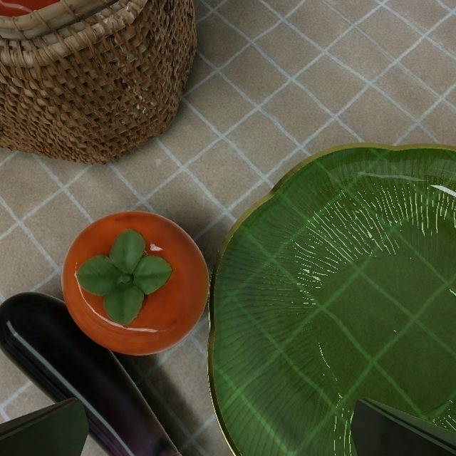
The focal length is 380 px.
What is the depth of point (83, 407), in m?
0.09
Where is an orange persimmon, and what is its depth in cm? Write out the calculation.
Position in the image: (120, 256)
Edge pixels: (82, 230), (187, 335)
Apparent size = sqrt((187 - 82)^2 + (335 - 230)^2) = 148 px
True size ≈ 8.4 cm
Distance = focal length * true size / apparent size = 380 * 8.4 / 148 = 21.6 cm
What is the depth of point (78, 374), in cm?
21.3
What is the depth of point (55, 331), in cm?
21.8
